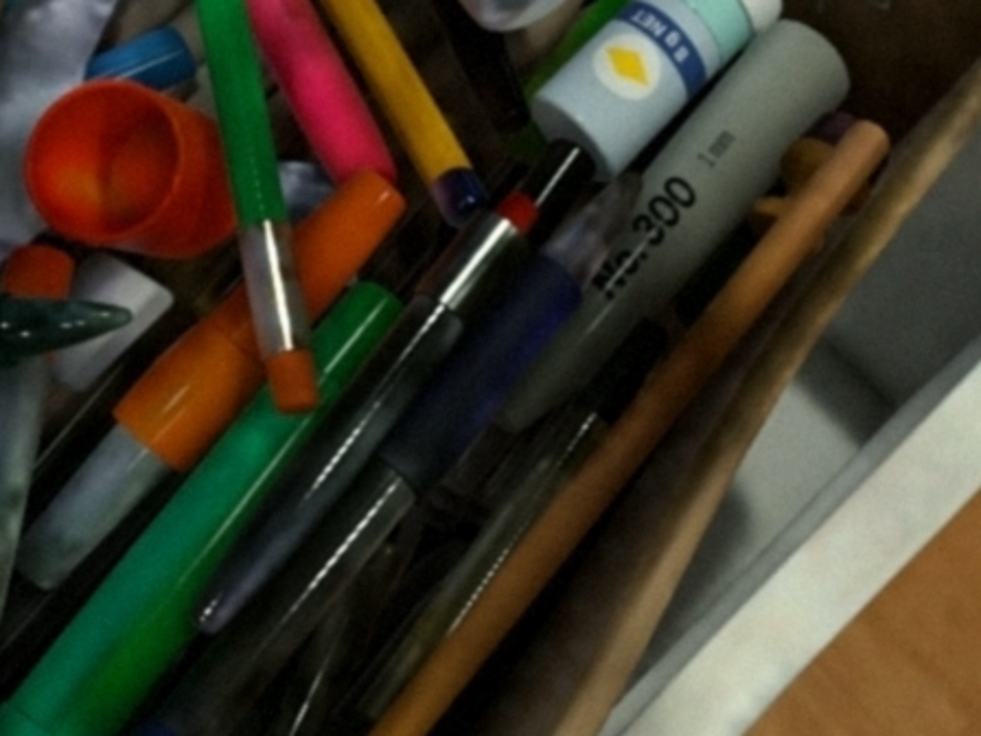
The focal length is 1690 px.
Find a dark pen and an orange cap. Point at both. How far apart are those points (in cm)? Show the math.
Dark pen: pixel (261, 537), depth ≈ 23.2 cm
Orange cap: pixel (132, 187), depth ≈ 26.5 cm
Offset across the image ≈ 5.9 cm
Depth offset = 26.5 − 23.2 = 3.3 cm
Distance = √(offset across the image² + depth offset²) = √(5.9² + 3.3²) = 6.8 cm
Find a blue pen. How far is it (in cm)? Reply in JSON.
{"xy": [200, 723], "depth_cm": 22.6}
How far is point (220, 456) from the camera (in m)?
0.239
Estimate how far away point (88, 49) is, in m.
0.271
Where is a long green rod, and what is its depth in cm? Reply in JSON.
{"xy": [252, 220], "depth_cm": 24.1}
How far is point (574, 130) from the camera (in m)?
0.271
